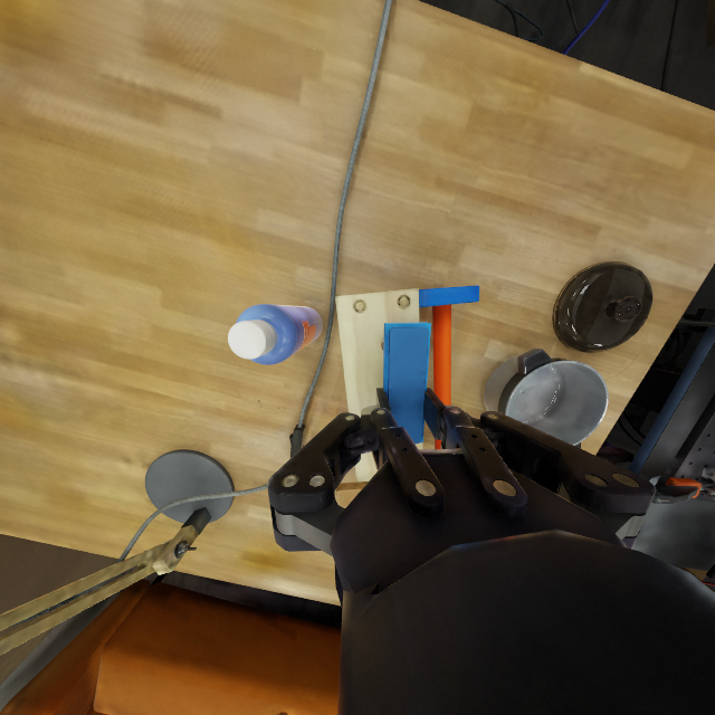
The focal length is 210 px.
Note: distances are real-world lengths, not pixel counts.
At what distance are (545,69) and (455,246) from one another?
0.199 meters

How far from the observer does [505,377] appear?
0.282 meters

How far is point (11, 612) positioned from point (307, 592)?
1.297 ft

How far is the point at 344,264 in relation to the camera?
28.3cm

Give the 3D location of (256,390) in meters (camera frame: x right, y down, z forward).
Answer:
(-0.157, 0.051, 0.324)

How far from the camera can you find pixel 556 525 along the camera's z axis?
0.200 feet

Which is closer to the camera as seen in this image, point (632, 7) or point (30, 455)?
point (30, 455)

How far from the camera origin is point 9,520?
385 mm

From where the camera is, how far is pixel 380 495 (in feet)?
0.238

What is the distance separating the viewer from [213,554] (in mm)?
399

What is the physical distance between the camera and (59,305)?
29.8 cm

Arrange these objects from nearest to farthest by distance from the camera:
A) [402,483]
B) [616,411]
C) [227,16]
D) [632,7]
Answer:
1. [402,483]
2. [227,16]
3. [616,411]
4. [632,7]

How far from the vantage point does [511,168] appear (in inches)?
10.10

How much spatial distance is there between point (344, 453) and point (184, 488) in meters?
0.410

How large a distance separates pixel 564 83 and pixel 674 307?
1.057 ft

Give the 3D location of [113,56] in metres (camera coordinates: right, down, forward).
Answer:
(-0.276, -0.340, 0.236)

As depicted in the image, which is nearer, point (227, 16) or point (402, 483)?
point (402, 483)
